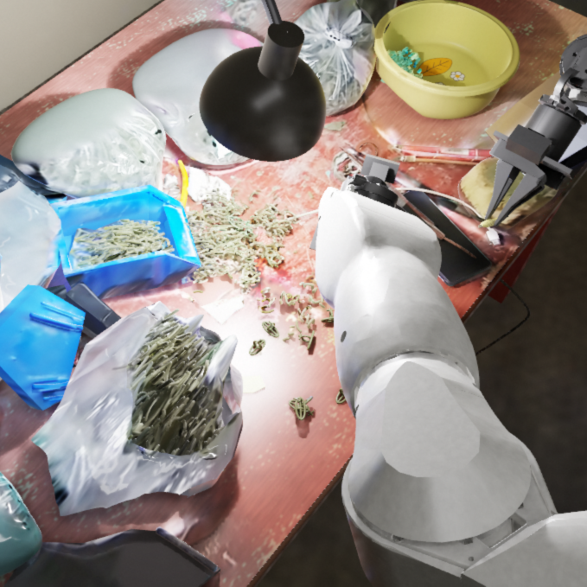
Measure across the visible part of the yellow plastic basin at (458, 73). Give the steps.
Actual span: about 22.4 cm
Edges: (393, 8), (493, 97)
Apparent span = sqrt((493 - 393)^2 + (97 - 8)^2) = 134 px
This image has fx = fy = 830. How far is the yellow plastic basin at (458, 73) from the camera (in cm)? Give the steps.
Depth = focal length * actual span / apparent span = 830 * 22.4 / 134 = 138.7 cm
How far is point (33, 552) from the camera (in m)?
0.919
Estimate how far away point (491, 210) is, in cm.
104.8
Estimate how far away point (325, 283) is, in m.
0.786
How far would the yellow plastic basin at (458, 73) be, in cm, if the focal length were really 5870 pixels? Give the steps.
Depth = focal length * actual span / apparent span = 5870 * 22.4 / 134 = 981.3 cm
